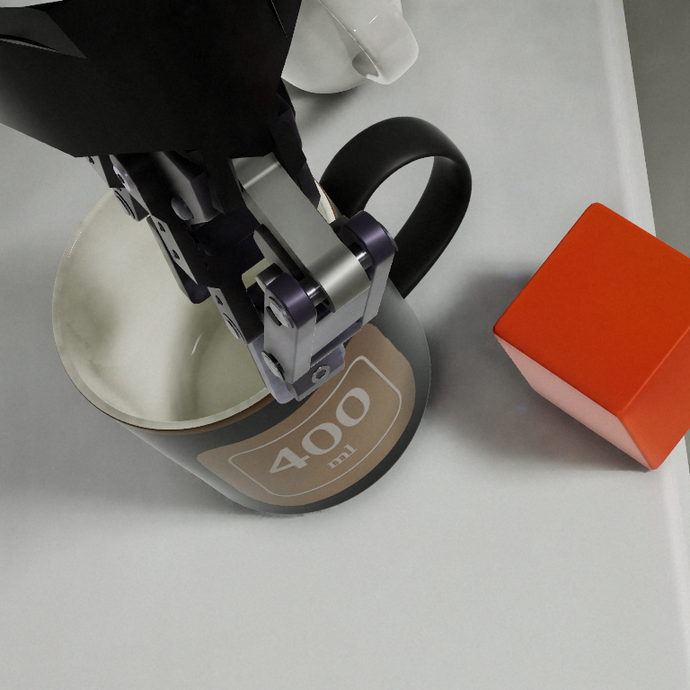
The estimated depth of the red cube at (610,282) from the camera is 0.523 m.
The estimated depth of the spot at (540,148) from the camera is 0.604 m.
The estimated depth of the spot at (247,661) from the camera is 0.573 m.
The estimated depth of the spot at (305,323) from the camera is 0.372 m.
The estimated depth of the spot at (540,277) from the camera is 0.531 m.
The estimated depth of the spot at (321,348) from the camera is 0.410 m.
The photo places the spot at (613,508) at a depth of 0.550 m.
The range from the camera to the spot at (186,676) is 0.578 m.
